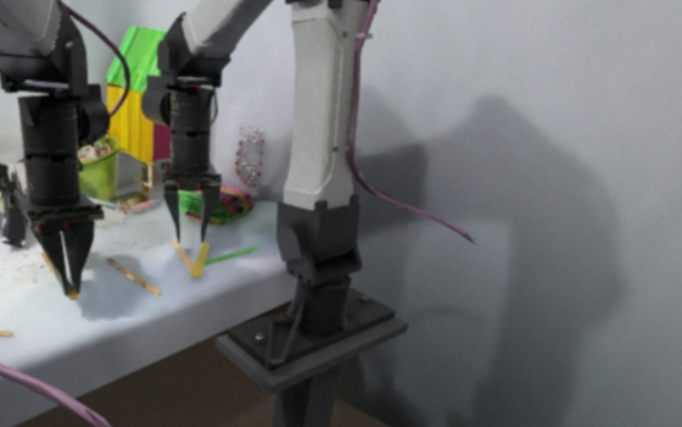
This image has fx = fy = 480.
1. How far away from the viewer does the spot at pixel (334, 93) sit, in centimetres? Round it. Answer in JSON.
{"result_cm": 48}
2. So how far is the spot at pixel (138, 59) from the spot at pixel (38, 204), in centimetres? Round it. Answer in JSON.
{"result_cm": 47}
3. Measured from the camera, is the spot at pixel (236, 153) farther than the spot at pixel (288, 249)? Answer in JSON.
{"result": true}
